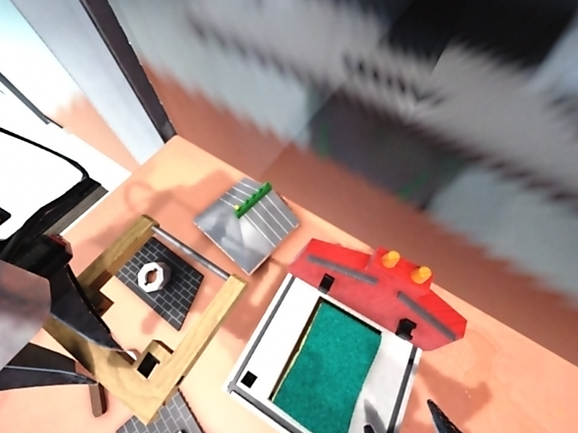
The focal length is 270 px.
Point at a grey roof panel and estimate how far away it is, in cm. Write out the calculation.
Position in the image: (243, 228)
Endpoints: (220, 248), (275, 193)
Apparent size = sqrt((275 - 220)**2 + (248 - 193)**2) = 78 px
Physical size ~ 11.2 cm
Depth = focal length * physical size / apparent size = 270 * 11.2 / 78 = 38.8 cm
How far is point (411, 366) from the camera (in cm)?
26.9
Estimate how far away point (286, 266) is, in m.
0.389
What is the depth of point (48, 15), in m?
0.413
